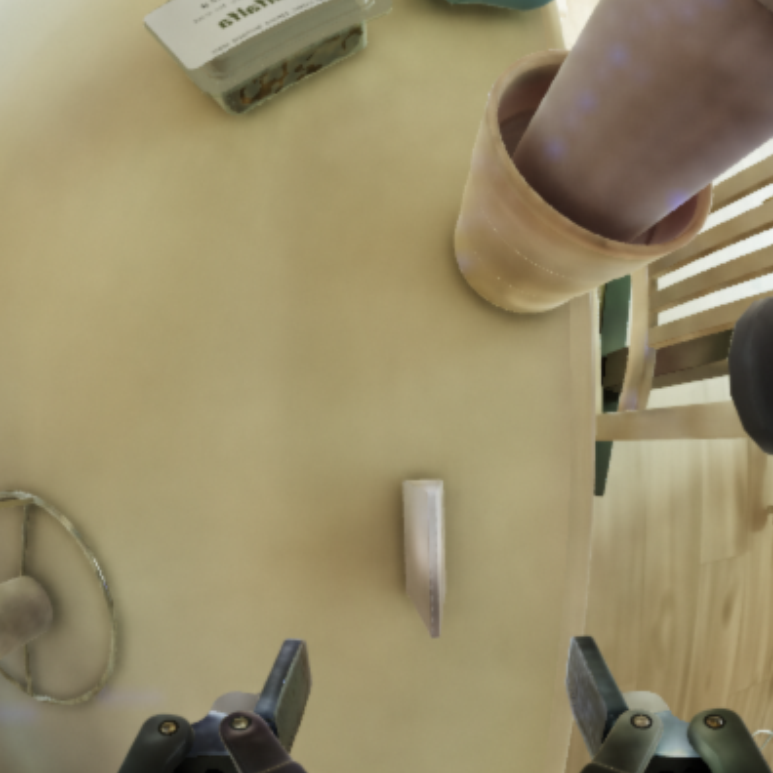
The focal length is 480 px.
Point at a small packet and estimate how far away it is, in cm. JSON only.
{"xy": [422, 533], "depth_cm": 22.0}
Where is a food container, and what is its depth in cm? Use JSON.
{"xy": [227, 100], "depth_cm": 25.3}
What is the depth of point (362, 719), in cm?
26.8
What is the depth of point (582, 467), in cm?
29.5
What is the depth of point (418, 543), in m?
0.230
